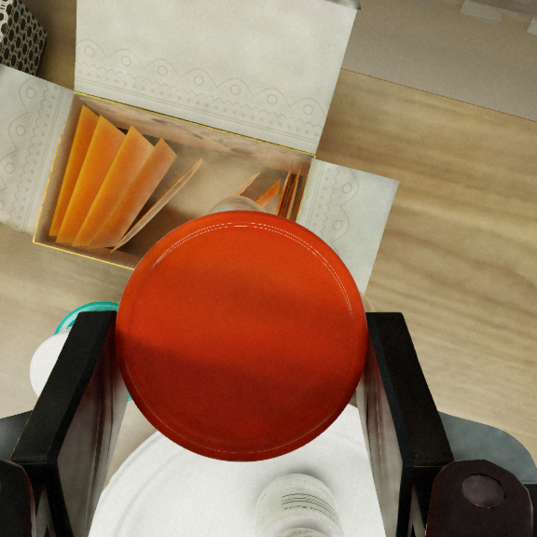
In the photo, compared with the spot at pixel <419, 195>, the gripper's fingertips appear lower.
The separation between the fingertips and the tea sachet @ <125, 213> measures 21.0 cm.
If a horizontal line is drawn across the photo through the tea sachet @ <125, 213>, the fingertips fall below it.
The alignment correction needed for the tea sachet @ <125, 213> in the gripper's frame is 6.3 cm to the left and 6.4 cm down.
